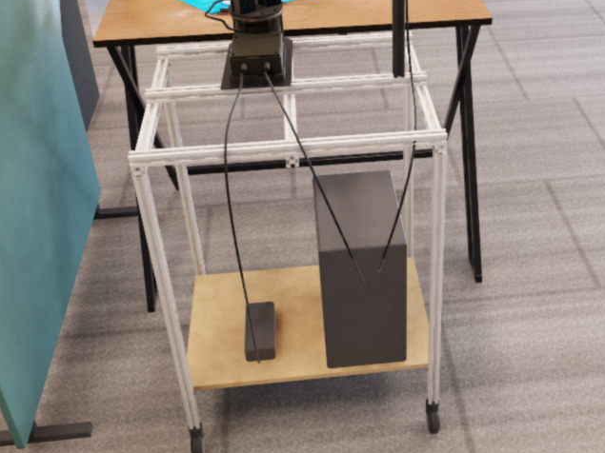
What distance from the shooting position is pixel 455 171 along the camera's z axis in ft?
8.15

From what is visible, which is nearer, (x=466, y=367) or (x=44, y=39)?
(x=466, y=367)

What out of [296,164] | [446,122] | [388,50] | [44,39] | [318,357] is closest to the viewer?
[296,164]

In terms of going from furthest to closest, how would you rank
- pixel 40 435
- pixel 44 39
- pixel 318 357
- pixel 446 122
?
pixel 446 122
pixel 44 39
pixel 40 435
pixel 318 357

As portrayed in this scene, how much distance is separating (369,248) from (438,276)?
5.38 inches

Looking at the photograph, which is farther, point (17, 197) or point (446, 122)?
point (446, 122)

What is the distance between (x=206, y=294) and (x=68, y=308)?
452mm

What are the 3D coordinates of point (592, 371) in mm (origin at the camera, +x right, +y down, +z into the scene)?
(651, 328, 1802)

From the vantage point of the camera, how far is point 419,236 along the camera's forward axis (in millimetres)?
2242

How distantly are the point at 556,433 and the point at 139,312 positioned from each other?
1.03 metres

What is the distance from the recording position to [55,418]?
184.0cm

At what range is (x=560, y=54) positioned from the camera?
10.127 ft

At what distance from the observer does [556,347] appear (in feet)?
6.13

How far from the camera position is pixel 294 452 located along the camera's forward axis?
170.7cm

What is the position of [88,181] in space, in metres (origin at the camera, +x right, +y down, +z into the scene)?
(-0.579, -0.126, 2.319)

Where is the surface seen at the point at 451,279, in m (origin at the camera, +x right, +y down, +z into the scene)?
(0.383, 0.136, 2.090)

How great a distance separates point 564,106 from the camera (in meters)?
2.76

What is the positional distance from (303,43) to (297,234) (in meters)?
0.78

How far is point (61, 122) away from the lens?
6.927 ft

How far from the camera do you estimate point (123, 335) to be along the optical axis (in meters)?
2.03

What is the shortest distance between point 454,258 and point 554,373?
0.45 metres

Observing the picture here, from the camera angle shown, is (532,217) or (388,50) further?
(388,50)

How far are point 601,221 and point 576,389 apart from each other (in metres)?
0.64
